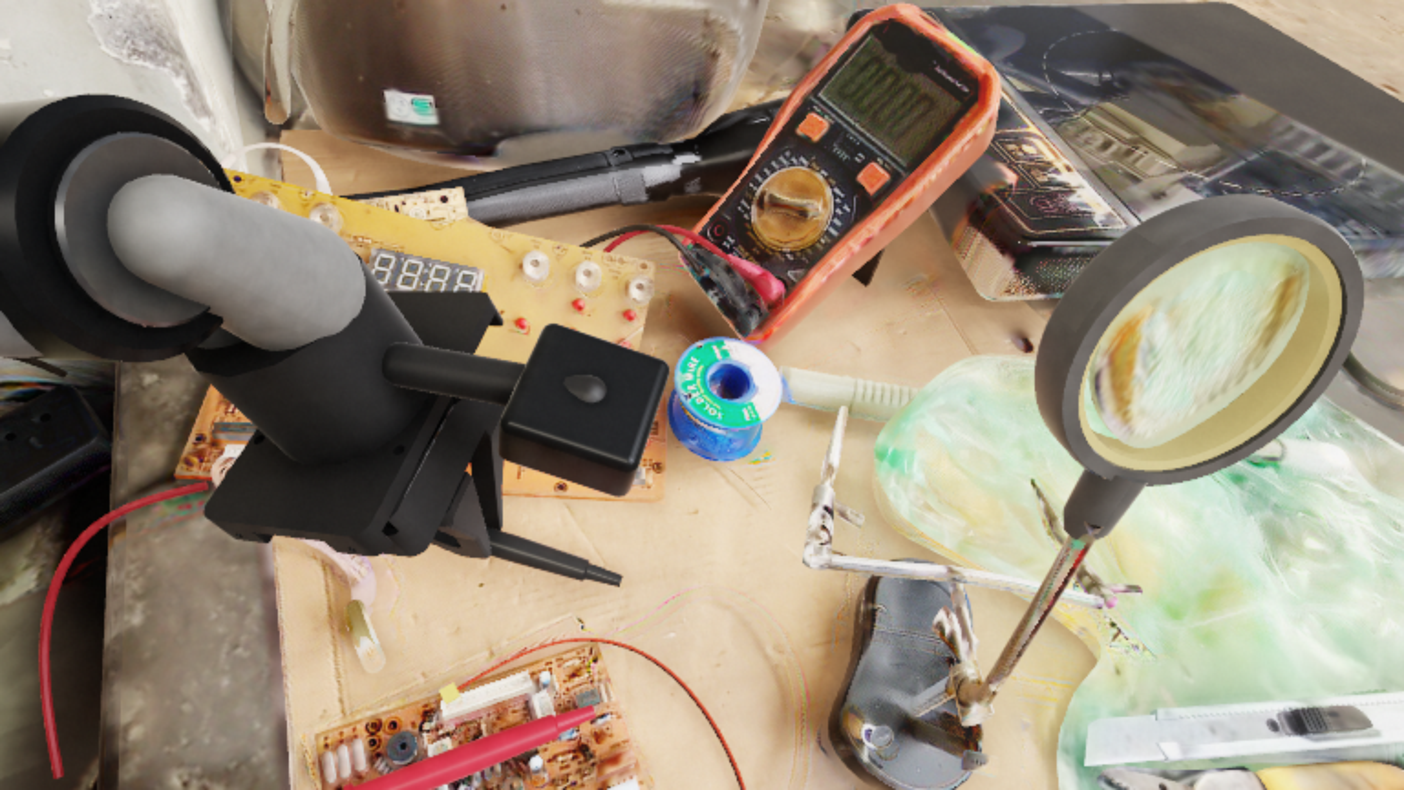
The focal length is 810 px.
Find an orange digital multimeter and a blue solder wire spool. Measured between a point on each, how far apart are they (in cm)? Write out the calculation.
Orange digital multimeter: at (779, 231), depth ≈ 41.8 cm
Blue solder wire spool: at (717, 384), depth ≈ 42.3 cm
Difference in the image plane ≈ 8.5 cm
Depth difference = 42.3 - 41.8 = 0.5 cm
Straight-line distance = √(difference in the image plane² + depth difference²) = √(8.5² + 0.5²) = 8.5 cm
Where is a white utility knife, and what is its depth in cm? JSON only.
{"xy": [1222, 737], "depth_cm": 36.0}
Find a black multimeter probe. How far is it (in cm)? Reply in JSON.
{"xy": [520, 547], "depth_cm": 34.6}
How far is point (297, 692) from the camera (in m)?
0.32
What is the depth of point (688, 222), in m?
0.51
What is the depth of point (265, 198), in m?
0.39
